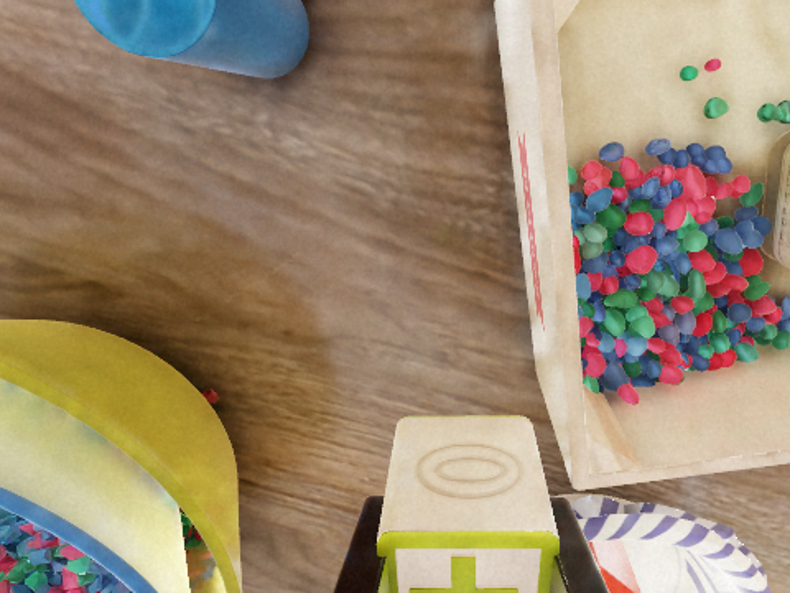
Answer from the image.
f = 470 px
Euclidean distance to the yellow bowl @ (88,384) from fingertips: 11 cm.
